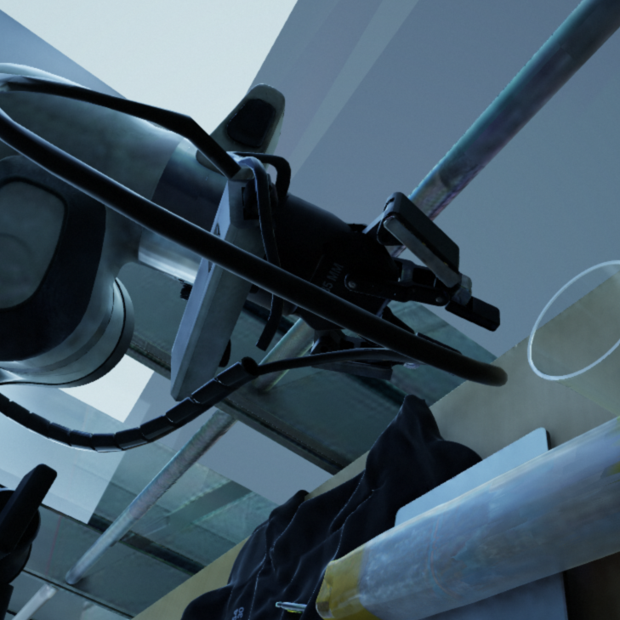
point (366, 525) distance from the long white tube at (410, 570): 8.4 in.
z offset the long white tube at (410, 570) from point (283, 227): 3.8 in.
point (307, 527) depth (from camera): 31.0 in.
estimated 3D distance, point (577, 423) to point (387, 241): 10.6 in.
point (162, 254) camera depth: 14.8 in.
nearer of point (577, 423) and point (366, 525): Point (577, 423).
